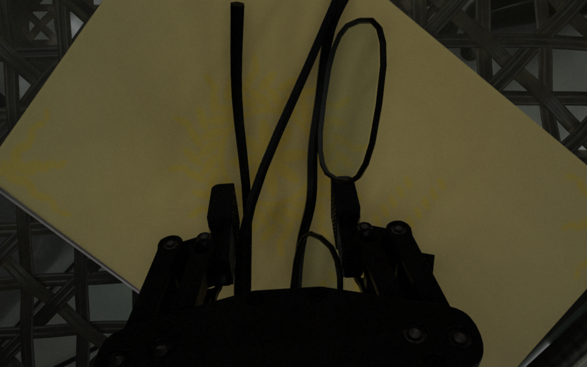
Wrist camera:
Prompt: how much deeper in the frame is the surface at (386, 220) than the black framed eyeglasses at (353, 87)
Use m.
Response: 0.049 metres.

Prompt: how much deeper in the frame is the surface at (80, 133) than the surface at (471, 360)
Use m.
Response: 0.089 metres.

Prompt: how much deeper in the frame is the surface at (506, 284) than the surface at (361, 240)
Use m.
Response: 0.053 metres.

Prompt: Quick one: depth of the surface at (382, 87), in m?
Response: 0.143 metres.

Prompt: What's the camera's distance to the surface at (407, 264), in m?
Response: 0.141 metres.

